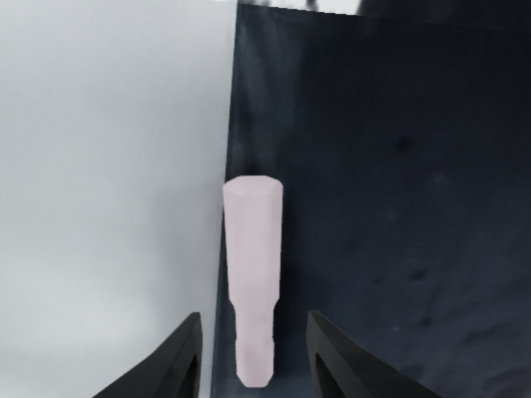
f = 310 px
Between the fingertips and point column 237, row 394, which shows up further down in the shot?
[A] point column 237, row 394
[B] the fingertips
[A] point column 237, row 394
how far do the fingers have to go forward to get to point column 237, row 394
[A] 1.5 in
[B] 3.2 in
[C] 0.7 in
[A] 1.5 in
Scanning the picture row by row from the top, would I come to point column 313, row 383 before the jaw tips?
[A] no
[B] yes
[A] no
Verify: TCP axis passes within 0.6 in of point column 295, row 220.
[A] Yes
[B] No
[B] No
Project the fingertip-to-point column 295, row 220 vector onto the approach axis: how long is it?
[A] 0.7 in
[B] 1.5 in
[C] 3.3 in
[B] 1.5 in
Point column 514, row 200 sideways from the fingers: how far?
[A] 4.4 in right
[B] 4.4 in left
[A] 4.4 in right
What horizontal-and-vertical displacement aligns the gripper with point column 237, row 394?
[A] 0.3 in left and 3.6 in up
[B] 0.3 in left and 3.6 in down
[B] 0.3 in left and 3.6 in down
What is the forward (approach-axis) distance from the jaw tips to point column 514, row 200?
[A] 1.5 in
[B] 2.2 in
[A] 1.5 in
